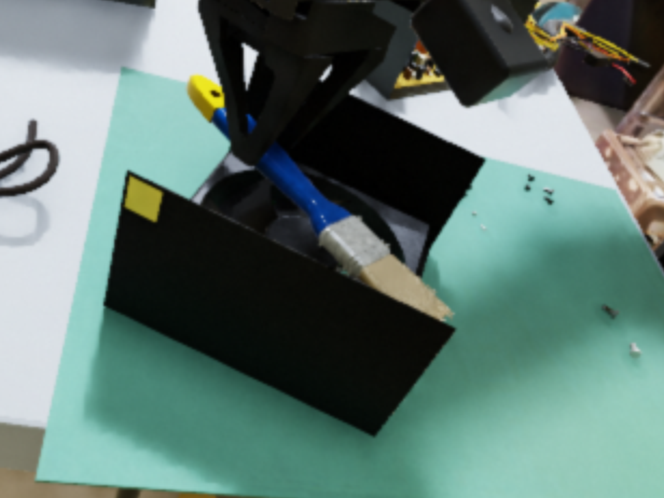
**Question:** For the green mat at (628, 434) and the spot at pixel (139, 65), which is farther from the camera? Reply in plain English.
**Answer:** The spot at pixel (139, 65) is further.

**Question:** For the black computer component at (363, 339) and the spot at pixel (451, 348), which is farther from the camera? Reply in plain English.
**Answer:** The spot at pixel (451, 348) is further.

**Question:** For the spot at pixel (292, 91) and the spot at pixel (279, 238), which is farther from the camera? Reply in plain English.
**Answer:** The spot at pixel (279, 238) is further.

**Question:** For the spot at pixel (386, 410) and the spot at pixel (606, 354), which is farther from the camera? Reply in plain English.
**Answer:** The spot at pixel (606, 354) is further.

**Question:** For this image, is the spot at pixel (518, 117) less than 27 cm away from the camera? Return a boolean.
**Answer:** false

**Question:** Kindly provide the distance between the black computer component at (363, 339) and the green mat at (628, 434). Reply in plain English.
**Answer:** Straight line: 18.9 cm.

**Question:** Please determine how far apart the spot at pixel (451, 348) and the spot at pixel (139, 65) are. Reply in plain English.
**Answer:** That's roughly 28.2 cm.

**Question:** How far is it from the spot at pixel (386, 410) over to the spot at pixel (292, 91)? Reply in plain English.
**Answer:** roughly 14.5 cm

